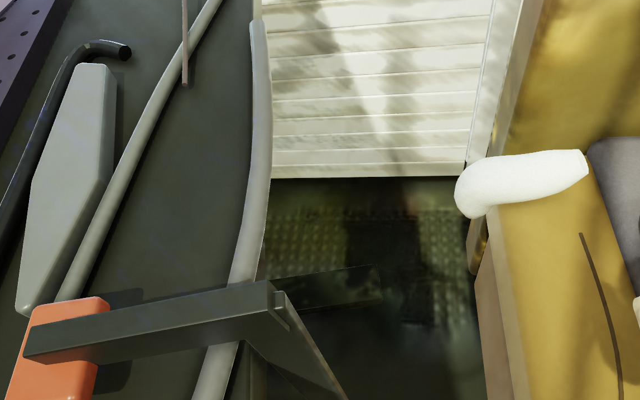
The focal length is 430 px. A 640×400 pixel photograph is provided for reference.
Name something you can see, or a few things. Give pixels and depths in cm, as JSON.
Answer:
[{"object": "thin brownish-pink rod", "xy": [185, 58], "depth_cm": 24.8}]

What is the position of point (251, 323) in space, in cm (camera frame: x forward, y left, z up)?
(12.7, 2.0, -3.6)

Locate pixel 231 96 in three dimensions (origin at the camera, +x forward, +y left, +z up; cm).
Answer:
(23.5, 4.8, 5.6)

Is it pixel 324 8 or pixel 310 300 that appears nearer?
pixel 324 8

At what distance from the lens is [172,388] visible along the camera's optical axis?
15.1 centimetres

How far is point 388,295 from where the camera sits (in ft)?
3.070

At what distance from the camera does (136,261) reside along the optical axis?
184mm

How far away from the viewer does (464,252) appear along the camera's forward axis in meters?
0.962

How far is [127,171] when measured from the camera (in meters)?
0.206

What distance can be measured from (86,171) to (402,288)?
2.688 feet

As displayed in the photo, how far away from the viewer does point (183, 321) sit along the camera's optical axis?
125 mm

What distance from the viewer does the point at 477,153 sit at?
2.684ft

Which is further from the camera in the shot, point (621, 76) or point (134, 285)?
point (621, 76)

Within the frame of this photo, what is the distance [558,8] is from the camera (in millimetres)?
393

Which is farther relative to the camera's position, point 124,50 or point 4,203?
point 124,50

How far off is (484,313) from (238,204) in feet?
2.265

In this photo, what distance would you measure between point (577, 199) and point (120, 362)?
497 mm

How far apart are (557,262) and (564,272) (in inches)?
0.48
